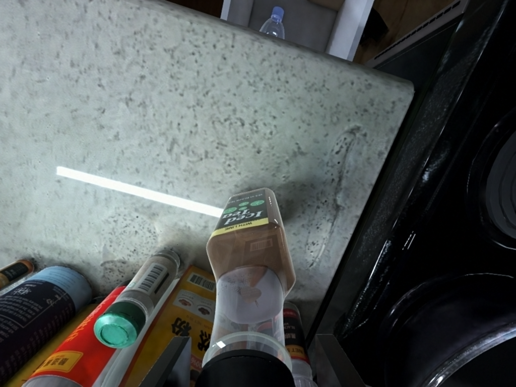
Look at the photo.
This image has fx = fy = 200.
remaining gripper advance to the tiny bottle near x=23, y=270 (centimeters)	19.9
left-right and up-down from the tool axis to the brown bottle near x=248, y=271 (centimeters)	left: 0.4, up: 2.9
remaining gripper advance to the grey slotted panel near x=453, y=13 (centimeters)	9.3
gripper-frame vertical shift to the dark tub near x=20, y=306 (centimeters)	down: 3.9
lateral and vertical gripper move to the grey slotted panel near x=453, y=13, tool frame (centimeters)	right: 21.4, up: 28.4
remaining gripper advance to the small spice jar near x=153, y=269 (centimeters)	15.7
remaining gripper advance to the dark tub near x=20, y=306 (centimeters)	15.2
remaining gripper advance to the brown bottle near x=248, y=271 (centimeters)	2.7
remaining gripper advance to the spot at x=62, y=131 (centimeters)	13.9
